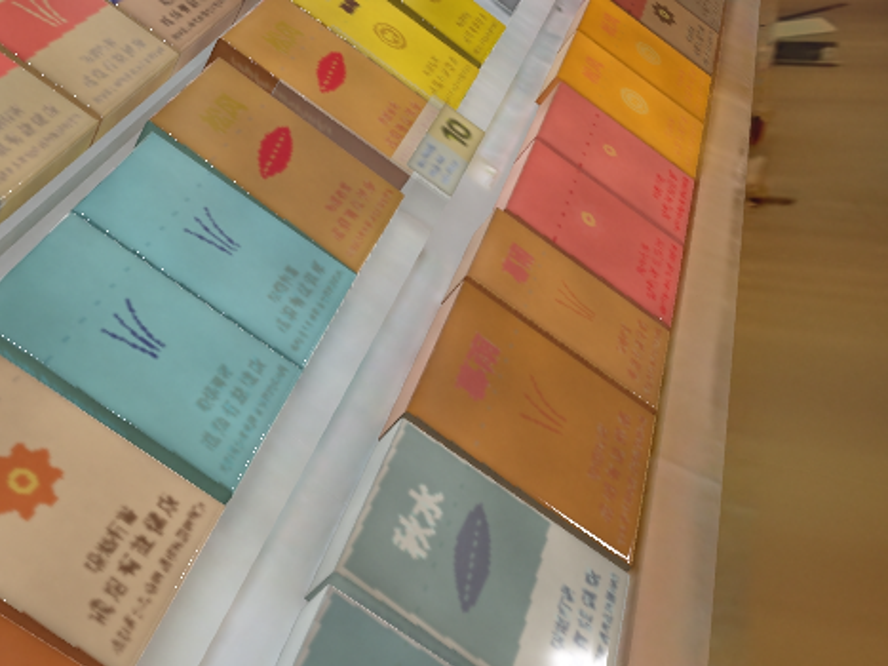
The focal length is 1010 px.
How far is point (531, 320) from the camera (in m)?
0.369
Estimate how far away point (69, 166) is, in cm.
31.2
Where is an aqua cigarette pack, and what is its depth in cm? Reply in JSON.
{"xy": [204, 227], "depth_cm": 31.1}
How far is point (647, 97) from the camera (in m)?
0.536
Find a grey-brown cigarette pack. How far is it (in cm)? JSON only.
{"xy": [700, 40], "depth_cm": 62.7}
